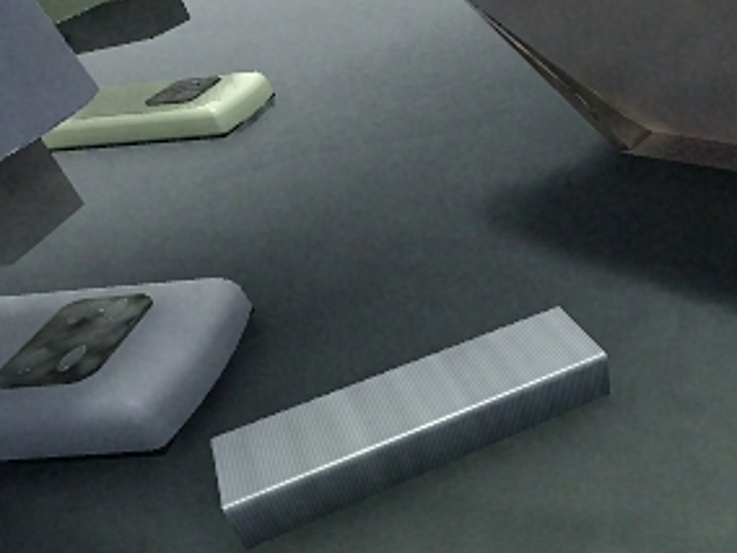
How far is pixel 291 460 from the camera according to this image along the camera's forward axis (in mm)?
77

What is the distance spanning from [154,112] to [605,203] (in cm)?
12.5

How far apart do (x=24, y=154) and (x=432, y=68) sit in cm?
14.0

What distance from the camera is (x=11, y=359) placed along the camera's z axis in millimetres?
106

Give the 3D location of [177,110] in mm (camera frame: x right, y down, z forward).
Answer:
(-44, -39, 201)

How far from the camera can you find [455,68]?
21.3cm

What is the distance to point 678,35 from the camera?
0.092 m

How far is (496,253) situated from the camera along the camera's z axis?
117mm

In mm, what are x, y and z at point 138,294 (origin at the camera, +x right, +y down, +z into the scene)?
(-31, 3, 114)

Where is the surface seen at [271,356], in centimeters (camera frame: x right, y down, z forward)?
(-1.3, 1.2, 10.7)

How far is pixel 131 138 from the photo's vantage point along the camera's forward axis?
0.208 metres

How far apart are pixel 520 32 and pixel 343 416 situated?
0.072 m

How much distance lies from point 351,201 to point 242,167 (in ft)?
0.129

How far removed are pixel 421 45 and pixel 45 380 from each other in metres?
0.177

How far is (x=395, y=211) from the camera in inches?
5.48

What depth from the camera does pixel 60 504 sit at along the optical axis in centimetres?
9.1

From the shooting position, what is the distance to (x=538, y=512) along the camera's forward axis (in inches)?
2.70
